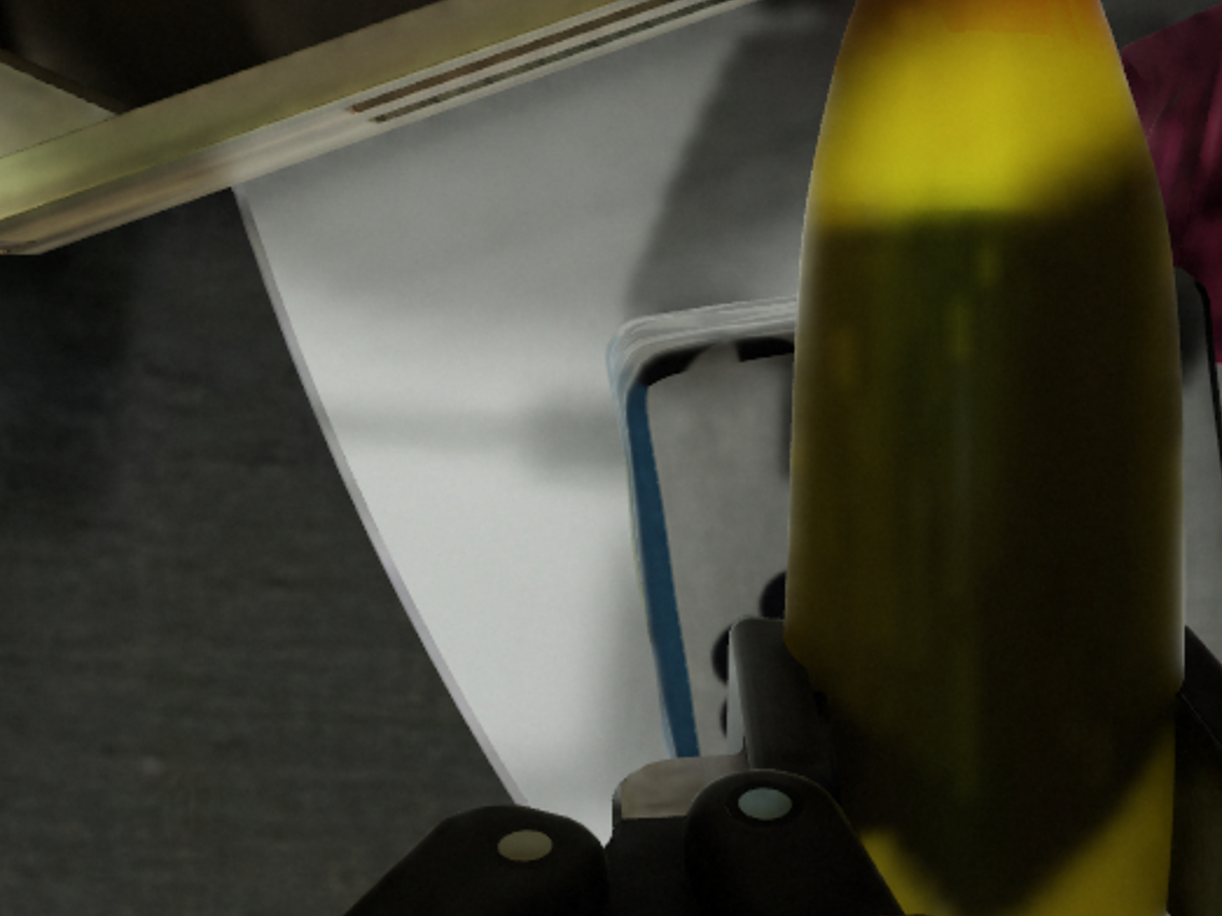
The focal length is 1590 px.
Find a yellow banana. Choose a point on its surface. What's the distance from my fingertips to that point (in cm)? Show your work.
Where the fingertips would meet: at (950, 699), depth ≈ 16.9 cm
Yellow banana: at (998, 452), depth ≈ 14.1 cm
Forward = object depth - fingertip depth = 14.1 - 16.9 = -2.8 cm
Right of the fingertips ≈ -0.2 cm
Down from the fingertips ≈ -2.7 cm
Straight-line distance = √(forward² + right² + down²) = √((-2.8)² + (-0.2)² + (-2.7)²) = 3.9 cm
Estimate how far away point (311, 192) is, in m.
0.290
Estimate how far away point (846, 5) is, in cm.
28.5
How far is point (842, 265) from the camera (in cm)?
15.0
